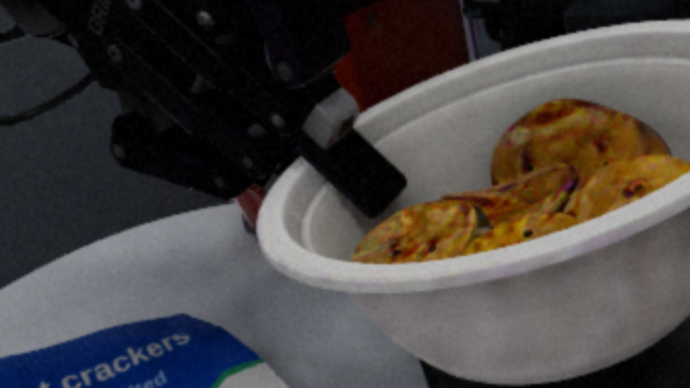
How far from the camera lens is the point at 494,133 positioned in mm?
277

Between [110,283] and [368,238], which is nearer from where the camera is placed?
[368,238]

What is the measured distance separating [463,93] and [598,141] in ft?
0.186

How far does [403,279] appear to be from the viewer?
15.5cm

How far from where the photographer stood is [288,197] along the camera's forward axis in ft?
0.758

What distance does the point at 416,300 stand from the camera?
0.573ft

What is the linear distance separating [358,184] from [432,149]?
0.044 m

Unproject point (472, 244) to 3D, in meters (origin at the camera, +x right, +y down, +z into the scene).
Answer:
(0.036, 0.014, 0.203)

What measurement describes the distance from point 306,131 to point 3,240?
5.072 feet

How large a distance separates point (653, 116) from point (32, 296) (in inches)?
15.96

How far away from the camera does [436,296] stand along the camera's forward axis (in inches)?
6.68

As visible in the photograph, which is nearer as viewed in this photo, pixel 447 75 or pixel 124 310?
pixel 447 75

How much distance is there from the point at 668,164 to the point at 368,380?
0.596ft

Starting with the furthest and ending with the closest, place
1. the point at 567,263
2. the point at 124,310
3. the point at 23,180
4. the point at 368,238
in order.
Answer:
1. the point at 23,180
2. the point at 124,310
3. the point at 368,238
4. the point at 567,263

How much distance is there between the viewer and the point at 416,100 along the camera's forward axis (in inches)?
10.91

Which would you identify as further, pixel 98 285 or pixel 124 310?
pixel 98 285

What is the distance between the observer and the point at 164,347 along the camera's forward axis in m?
0.349

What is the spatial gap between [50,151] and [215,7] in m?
1.556

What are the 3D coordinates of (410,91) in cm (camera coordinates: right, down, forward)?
(2.5, -3.8, 27.9)

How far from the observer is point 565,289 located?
0.161 metres

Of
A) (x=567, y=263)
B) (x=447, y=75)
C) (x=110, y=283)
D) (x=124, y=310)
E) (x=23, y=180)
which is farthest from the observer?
(x=23, y=180)

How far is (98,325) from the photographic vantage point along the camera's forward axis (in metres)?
0.443

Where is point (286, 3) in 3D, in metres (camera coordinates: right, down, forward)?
(-0.016, -0.055, 0.223)
